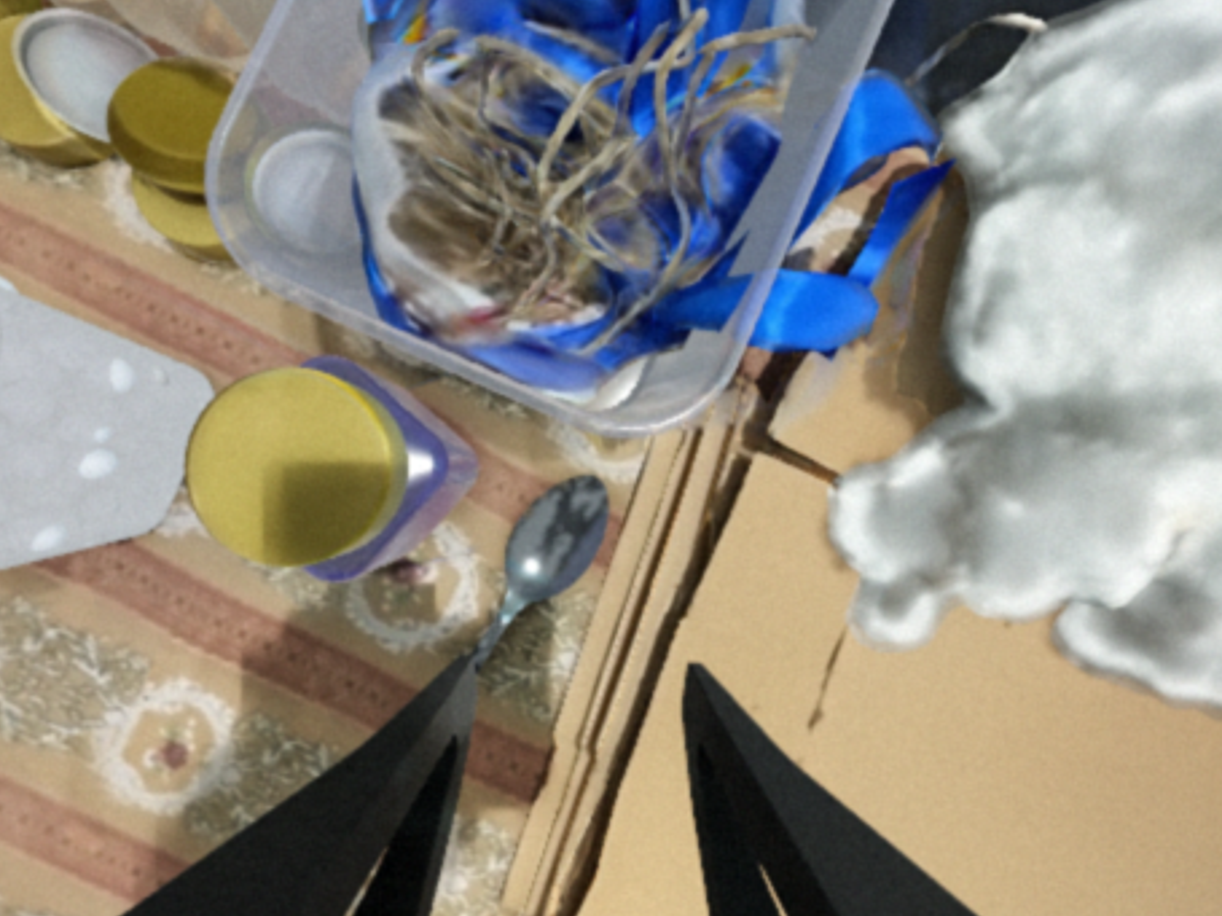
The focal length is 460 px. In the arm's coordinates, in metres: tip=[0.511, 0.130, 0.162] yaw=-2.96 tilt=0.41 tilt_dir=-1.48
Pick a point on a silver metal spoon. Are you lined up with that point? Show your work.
Silver metal spoon: at (576, 527)
Where the gripper would land: (574, 575)
Error right in the image ≈ 0.000 m
Error up in the image ≈ 0.022 m
Image right, in the arm's axes = (cos(yaw), sin(yaw)) = (cos(-2.96), sin(-2.96)) = (-0.984, -0.181)
Image up, in the arm's axes = (-sin(yaw), cos(yaw)) = (0.181, -0.984)
Move = error right · image right + error up · image up = 0.000 · (-0.984, -0.181) + 0.022 · (0.181, -0.984) = (0.004, -0.022) m
Goal = tip + move = (0.511, 0.130) + (0.004, -0.022) = (0.515, 0.108) m
Length of the move = √(0.004² + (-0.022)²) = 0.022 m
Lined up (within 0.02 m)? 0.022 ≥ 0.02, so no
